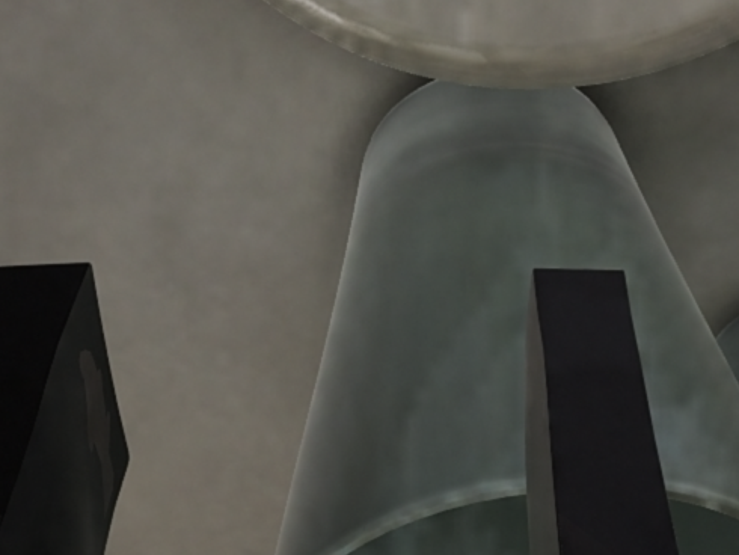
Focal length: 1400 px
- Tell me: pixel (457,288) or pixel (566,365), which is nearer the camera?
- pixel (566,365)
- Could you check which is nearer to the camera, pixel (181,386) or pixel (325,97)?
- pixel (325,97)
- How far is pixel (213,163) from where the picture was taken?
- 30.5 cm
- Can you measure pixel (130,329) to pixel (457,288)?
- 13.5 cm
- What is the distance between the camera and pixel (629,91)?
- 29.3 cm
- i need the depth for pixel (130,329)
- 33.7 cm
